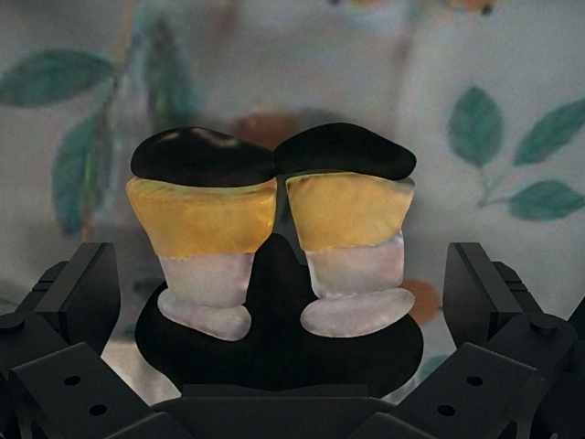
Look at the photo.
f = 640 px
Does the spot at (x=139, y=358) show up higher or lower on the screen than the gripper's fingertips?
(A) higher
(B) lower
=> B
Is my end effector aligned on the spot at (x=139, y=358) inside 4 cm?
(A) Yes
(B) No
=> B
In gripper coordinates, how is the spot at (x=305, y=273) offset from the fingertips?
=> Right by 0.7 cm, down by 0.6 cm and forward by 0.7 cm
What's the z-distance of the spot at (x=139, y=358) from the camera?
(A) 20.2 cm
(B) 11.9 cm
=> A
